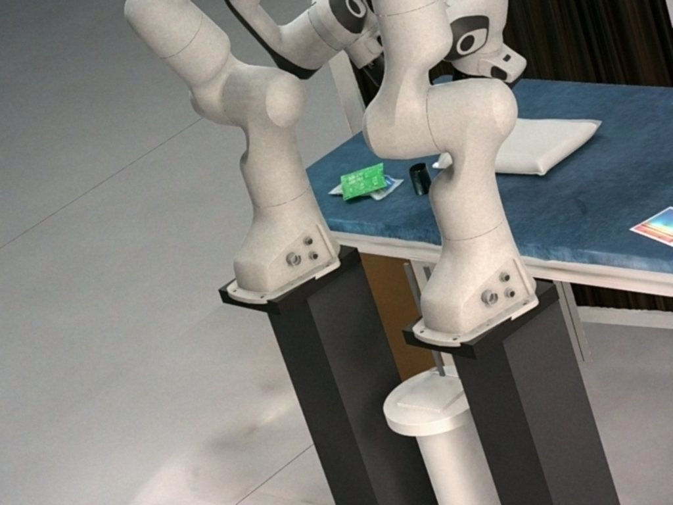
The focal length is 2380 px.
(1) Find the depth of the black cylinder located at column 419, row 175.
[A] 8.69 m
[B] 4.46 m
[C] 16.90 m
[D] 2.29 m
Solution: B
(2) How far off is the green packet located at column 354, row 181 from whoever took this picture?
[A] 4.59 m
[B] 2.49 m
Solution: A
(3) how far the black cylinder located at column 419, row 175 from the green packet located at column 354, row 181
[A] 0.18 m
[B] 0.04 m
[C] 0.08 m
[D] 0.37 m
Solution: A
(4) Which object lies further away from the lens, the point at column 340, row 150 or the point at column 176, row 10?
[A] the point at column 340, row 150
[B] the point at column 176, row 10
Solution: A
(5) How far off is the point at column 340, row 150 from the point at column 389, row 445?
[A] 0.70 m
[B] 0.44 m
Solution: A
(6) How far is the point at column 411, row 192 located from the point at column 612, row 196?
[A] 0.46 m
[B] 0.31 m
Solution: A
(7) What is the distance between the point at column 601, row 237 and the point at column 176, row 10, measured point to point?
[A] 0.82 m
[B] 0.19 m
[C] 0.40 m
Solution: A
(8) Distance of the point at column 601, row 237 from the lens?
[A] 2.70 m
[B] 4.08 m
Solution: B
